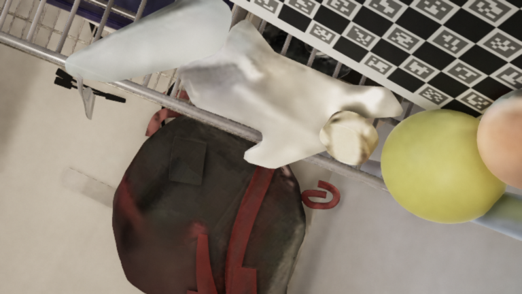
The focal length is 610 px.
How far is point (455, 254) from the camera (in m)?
0.628
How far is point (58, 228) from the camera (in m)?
1.105
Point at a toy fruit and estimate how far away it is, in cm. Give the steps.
Position in the image: (430, 148)
Opposite edges: (416, 113), (462, 222)
Apparent size = √((462 − 416)² + (222 − 113)²) = 118 px
Physical size ≈ 7.2 cm
Distance from the camera = focal length × physical size ÷ apparent size = 610 × 7.2 ÷ 118 = 37.2 cm
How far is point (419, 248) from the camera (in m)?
0.711
